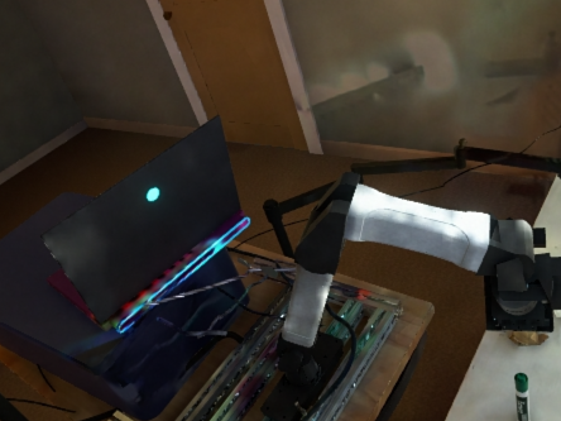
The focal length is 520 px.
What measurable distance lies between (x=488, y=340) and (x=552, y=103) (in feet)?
5.764

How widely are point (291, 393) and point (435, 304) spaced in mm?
1288

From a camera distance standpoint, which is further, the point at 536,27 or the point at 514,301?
the point at 536,27

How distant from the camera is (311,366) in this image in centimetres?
95.9

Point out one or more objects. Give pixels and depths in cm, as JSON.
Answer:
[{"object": "laptop computer", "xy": [106, 262], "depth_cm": 93.4}]

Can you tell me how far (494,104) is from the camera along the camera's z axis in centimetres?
243.2

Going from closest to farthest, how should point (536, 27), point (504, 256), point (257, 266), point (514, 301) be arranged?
point (504, 256)
point (514, 301)
point (257, 266)
point (536, 27)

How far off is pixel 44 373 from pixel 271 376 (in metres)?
0.589

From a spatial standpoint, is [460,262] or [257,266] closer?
[460,262]

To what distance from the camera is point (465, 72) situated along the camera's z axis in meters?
2.422

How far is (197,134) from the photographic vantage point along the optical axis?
0.960 metres

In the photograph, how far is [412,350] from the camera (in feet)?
3.468

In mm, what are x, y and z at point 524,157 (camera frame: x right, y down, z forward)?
(518, -112, 1075)

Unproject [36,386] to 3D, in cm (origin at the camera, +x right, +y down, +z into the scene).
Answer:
(-57.3, 41.4, 126.7)

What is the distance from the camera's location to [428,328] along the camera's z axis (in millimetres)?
2015

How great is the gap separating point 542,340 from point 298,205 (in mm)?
643

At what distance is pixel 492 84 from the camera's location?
2.378 meters

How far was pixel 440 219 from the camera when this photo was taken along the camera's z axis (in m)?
0.658
